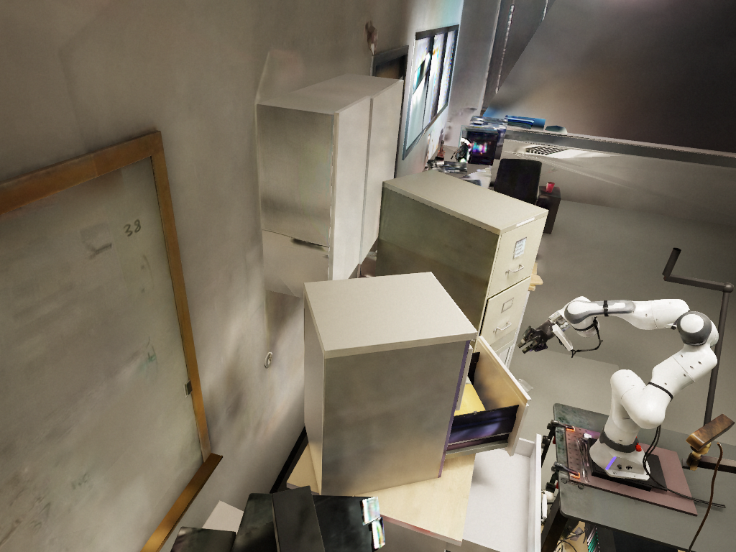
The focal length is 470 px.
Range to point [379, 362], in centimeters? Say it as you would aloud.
one hundred forty-one centimetres

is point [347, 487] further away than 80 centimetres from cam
yep

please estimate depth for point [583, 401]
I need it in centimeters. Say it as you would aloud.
three hundred forty-six centimetres

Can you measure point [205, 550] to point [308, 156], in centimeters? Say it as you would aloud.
one hundred twenty-four centimetres

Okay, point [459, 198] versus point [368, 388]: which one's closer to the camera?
point [368, 388]

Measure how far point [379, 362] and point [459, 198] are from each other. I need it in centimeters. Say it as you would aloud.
one hundred nine centimetres

